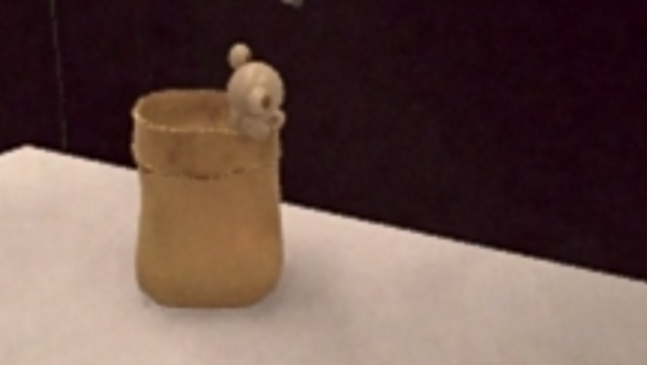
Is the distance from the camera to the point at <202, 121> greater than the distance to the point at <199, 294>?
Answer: Yes.
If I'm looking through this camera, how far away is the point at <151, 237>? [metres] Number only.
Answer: 0.277
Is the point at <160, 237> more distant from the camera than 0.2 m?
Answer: Yes.
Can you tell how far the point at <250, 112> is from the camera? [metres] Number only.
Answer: 0.266
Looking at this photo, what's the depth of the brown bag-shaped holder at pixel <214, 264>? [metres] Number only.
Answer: 0.278
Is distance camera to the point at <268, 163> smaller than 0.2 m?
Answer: No.
